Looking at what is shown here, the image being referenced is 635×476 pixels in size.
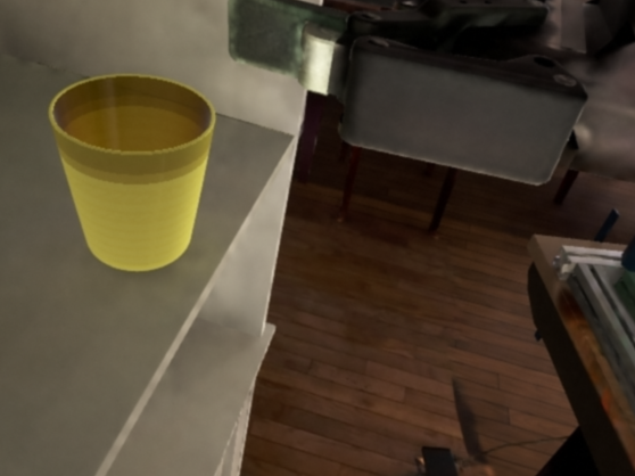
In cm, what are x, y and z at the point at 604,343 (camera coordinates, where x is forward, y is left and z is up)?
(74.6, -37.9, -13.9)

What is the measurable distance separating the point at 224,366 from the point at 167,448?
0.100 meters

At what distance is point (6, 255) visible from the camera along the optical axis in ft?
0.963

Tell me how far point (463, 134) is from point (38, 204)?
0.275 meters

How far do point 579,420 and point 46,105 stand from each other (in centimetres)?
77.6

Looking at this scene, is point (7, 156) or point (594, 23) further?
point (7, 156)

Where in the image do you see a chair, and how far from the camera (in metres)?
(450, 186), 2.060 metres

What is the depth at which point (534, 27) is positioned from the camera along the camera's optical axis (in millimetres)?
178

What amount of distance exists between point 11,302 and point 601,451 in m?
0.747

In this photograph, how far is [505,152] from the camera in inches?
5.72

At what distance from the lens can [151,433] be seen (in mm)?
499

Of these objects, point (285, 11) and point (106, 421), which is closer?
point (285, 11)

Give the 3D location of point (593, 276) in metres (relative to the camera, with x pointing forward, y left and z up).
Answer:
(0.824, -0.404, -0.056)

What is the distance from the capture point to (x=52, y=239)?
0.308m

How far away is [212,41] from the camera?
1.341 feet

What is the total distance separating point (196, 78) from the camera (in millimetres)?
430

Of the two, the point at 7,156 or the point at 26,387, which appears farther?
the point at 7,156

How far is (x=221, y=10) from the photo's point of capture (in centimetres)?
39.3

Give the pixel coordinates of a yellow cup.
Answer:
[124, 161]
